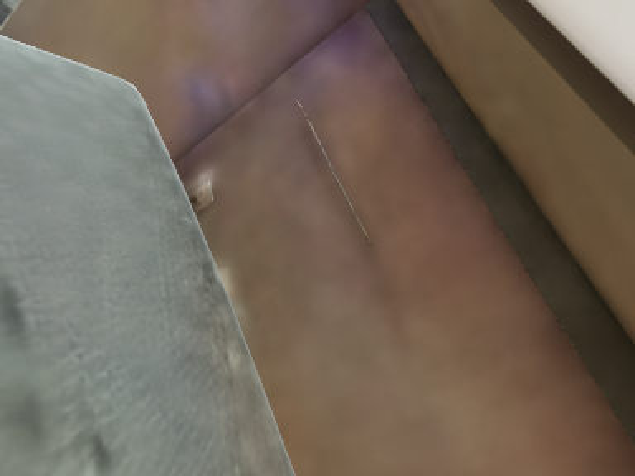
Distance from camera: which is greater, the surface at (47, 85) or the surface at (480, 285)? Looks like the surface at (480, 285).
Please estimate how far the surface at (490, 309) lies from the surface at (60, 154). Give it in m. The distance is about 0.530 metres.
what is distance of the surface at (536, 103) to the camera
Give it in m. About 0.276 metres from the camera.
Camera distance of the surface at (265, 220) (m)? 0.806 metres from the camera.
